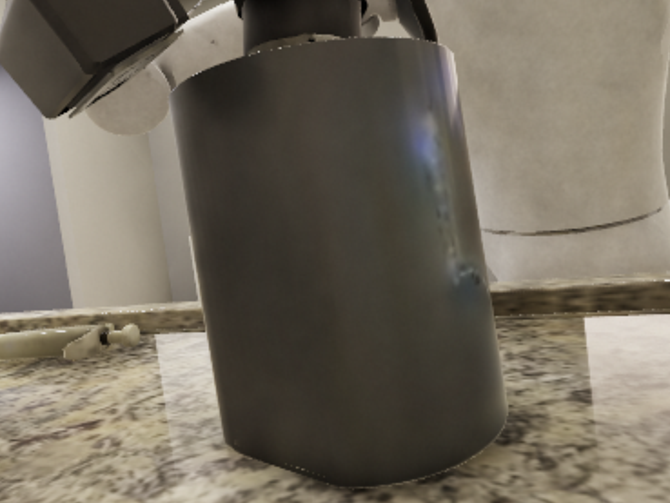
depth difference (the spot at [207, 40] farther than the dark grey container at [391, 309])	36 cm
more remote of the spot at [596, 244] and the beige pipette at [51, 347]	The spot at [596, 244]
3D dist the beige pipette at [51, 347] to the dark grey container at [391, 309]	35 cm
